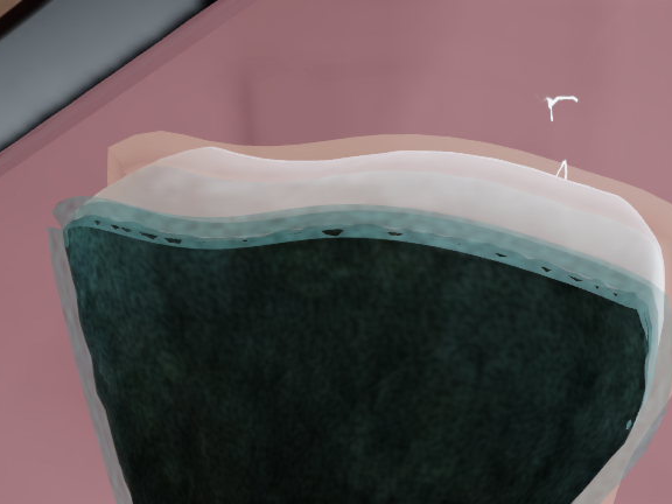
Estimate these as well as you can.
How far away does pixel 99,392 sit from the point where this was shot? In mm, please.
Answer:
74 mm
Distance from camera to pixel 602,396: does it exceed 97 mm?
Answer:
no
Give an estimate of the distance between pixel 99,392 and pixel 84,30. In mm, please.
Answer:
73 mm
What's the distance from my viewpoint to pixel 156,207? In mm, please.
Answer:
72 mm
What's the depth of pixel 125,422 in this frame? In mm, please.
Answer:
73 mm
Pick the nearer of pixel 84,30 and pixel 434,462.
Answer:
pixel 434,462
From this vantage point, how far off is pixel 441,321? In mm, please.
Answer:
63 mm
